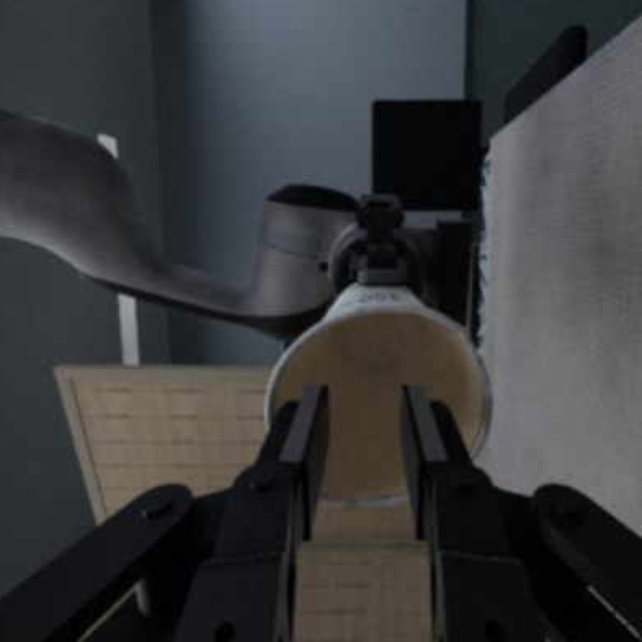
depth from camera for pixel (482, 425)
I'd say 0.120m.

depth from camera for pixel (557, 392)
I'd say 0.418m.

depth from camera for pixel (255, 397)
I'd say 0.903m.

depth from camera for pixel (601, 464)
I'd say 0.341m.

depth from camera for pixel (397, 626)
I'd say 0.786m.

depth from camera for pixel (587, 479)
I'd say 0.368m.

